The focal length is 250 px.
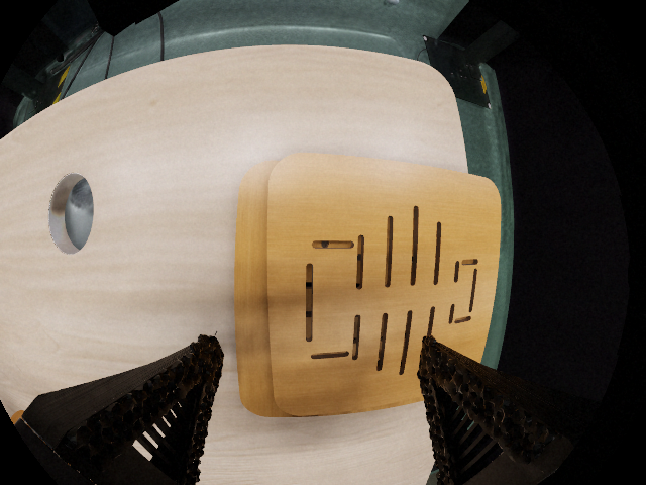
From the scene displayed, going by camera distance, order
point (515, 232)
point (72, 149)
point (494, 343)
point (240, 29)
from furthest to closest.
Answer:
1. point (494, 343)
2. point (515, 232)
3. point (240, 29)
4. point (72, 149)

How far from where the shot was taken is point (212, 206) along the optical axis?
110 millimetres

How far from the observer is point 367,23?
773 mm

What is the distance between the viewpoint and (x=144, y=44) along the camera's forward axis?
2.033 feet

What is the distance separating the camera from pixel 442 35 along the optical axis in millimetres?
774

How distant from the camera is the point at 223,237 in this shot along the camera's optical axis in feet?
0.367

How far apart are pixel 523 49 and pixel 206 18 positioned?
141.5 centimetres

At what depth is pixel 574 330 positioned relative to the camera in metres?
0.526

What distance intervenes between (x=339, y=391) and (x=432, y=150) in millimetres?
147

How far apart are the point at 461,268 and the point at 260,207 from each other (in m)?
0.114

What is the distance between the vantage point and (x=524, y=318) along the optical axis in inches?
31.52

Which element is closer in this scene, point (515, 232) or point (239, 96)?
point (239, 96)

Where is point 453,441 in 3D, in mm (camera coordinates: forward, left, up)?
(59, -46, -71)

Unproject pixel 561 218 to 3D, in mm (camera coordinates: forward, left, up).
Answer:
(618, -896, 89)

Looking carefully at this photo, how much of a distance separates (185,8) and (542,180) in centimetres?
170.8

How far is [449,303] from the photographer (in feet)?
0.416

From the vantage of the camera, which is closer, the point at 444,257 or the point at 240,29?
the point at 444,257
